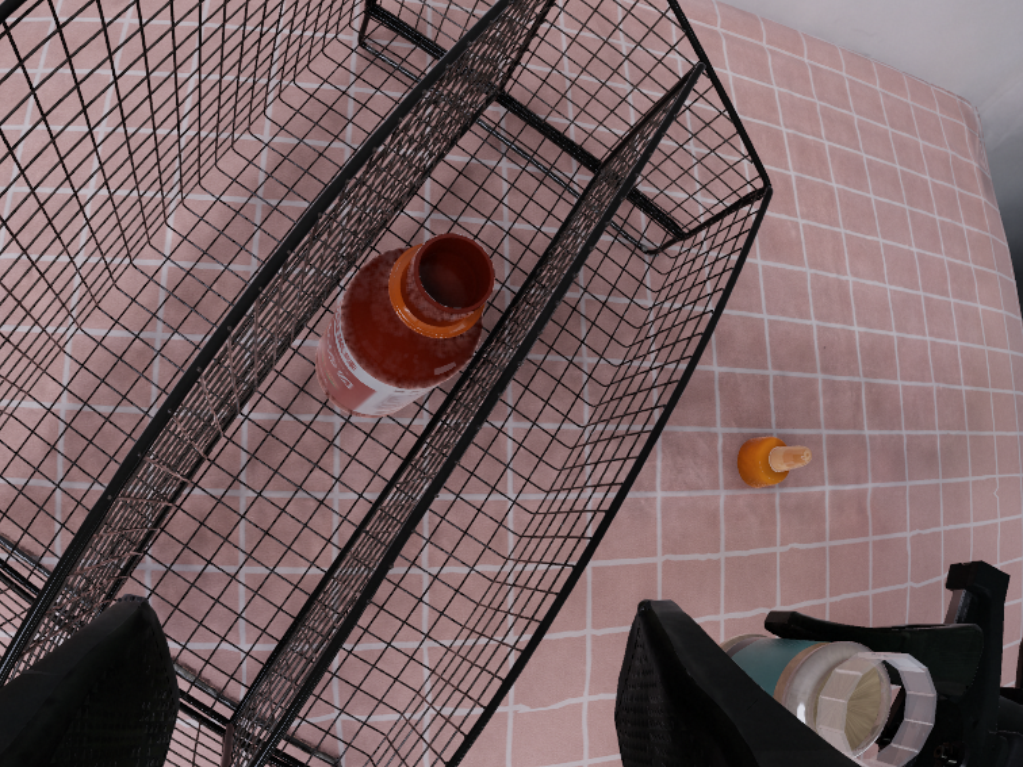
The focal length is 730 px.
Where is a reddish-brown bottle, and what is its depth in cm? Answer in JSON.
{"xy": [440, 299], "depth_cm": 22.1}
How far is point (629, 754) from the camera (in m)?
0.088
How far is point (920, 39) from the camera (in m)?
0.527
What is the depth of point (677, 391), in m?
0.293
